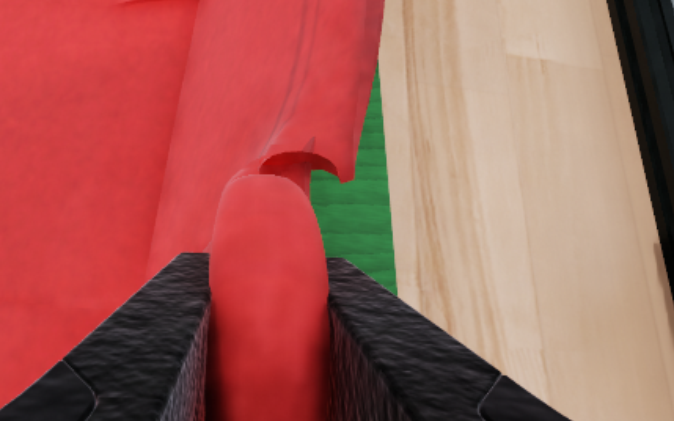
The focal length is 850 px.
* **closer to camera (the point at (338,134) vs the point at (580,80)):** the point at (338,134)
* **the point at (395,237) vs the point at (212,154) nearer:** the point at (212,154)
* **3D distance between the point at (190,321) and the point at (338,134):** 5 cm
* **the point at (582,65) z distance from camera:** 41 cm
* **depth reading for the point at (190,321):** 8 cm
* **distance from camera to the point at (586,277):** 35 cm
